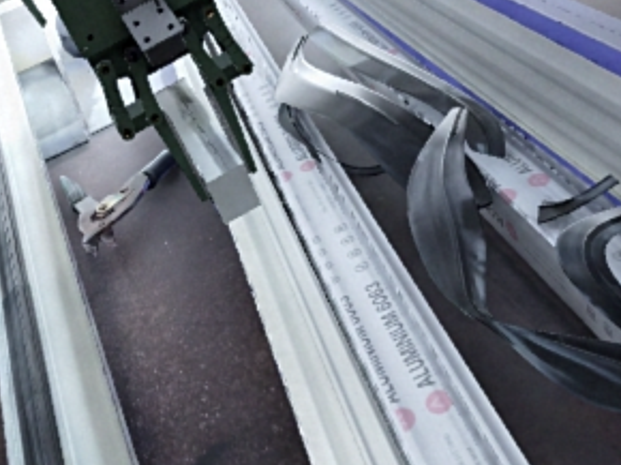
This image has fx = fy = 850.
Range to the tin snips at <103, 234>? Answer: Seen from the camera, the tin snips at <103, 234> lies at a depth of 0.841 metres.
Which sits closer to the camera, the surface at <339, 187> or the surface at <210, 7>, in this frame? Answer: Of the surface at <339, 187> and the surface at <210, 7>, nearest the camera position is the surface at <210, 7>.
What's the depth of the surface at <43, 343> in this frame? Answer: The distance from the camera to the surface at <43, 343> is 0.734 metres.
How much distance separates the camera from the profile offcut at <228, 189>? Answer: From where the picture was taken, the profile offcut at <228, 189> is about 0.600 metres away.
